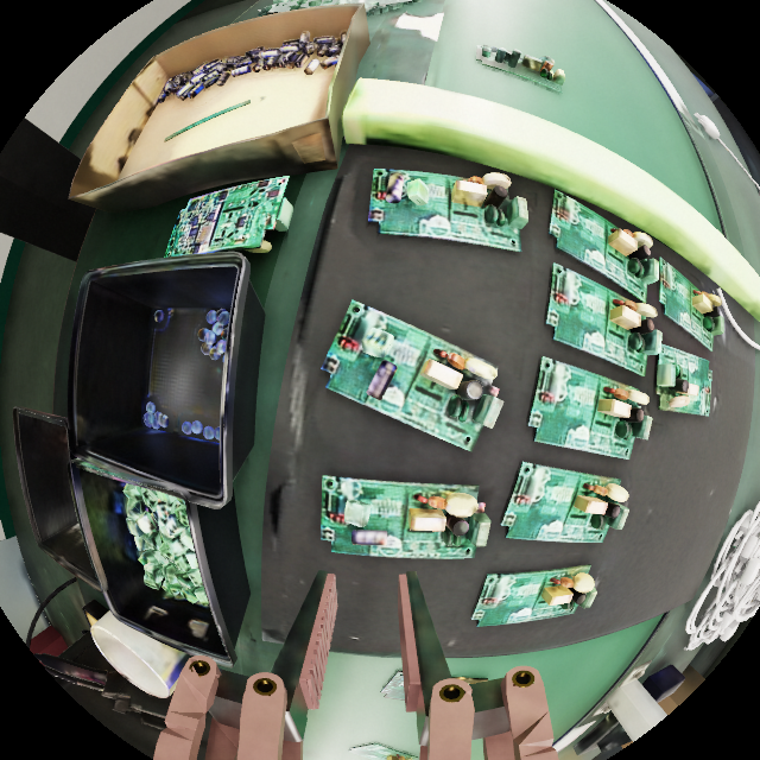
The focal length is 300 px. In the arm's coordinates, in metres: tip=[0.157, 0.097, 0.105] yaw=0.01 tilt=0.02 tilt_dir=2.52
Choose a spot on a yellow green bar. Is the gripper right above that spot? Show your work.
Yellow green bar: at (464, 125)
Going straight down, the gripper lands at: (371, 544)
Error right in the image ≈ 0.053 m
Error up in the image ≈ 0.233 m
Image right, in the arm's axes = (cos(yaw), sin(yaw)) = (cos(0.01), sin(0.01)) = (1.000, 0.010)
Image up, in the arm's axes = (-sin(yaw), cos(yaw)) = (-0.010, 1.000)
Move = error right × image right + error up × image up = 0.053 × (1.000, 0.010) + 0.233 × (-0.010, 1.000) = (0.051, 0.234) m
New position = tip + move = (0.157, 0.097) + (0.051, 0.234) = (0.208, 0.331) m
Distance to move = √(0.051² + 0.234²) = 0.239 m
Lined up (within 0.02 m)? 0.239 ≥ 0.02, so no
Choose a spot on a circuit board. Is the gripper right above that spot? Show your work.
Circuit board: at (587, 399)
Going straight down, the gripper lands at: (371, 544)
Error right in the image ≈ 0.124 m
Error up in the image ≈ 0.078 m
Image right, in the arm's axes = (cos(yaw), sin(yaw)) = (cos(0.01), sin(0.01)) = (1.000, 0.010)
Image up, in the arm's axes = (-sin(yaw), cos(yaw)) = (-0.010, 1.000)
Move = error right × image right + error up × image up = 0.124 × (1.000, 0.010) + 0.078 × (-0.010, 1.000) = (0.123, 0.079) m
New position = tip + move = (0.157, 0.097) + (0.123, 0.079) = (0.280, 0.176) m
Distance to move = √(0.123² + 0.079²) = 0.146 m
Lined up (within 0.02 m)? 0.146 ≥ 0.02, so no
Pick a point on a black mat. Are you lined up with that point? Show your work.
Black mat: at (663, 576)
Going straight down, the gripper lands at: (371, 544)
Error right in the image ≈ 0.263 m
Error up in the image ≈ -0.091 m
Image right, in the arm's axes = (cos(yaw), sin(yaw)) = (cos(0.01), sin(0.01)) = (1.000, 0.010)
Image up, in the arm's axes = (-sin(yaw), cos(yaw)) = (-0.010, 1.000)
Move = error right × image right + error up × image up = 0.263 × (1.000, 0.010) + (-0.091) × (-0.010, 1.000) = (0.264, -0.088) m
New position = tip + move = (0.157, 0.097) + (0.264, -0.088) = (0.421, 0.009) m
Distance to move = √(0.264² + (-0.088)²) = 0.278 m
Lined up (within 0.02 m)? 0.278 ≥ 0.02, so no
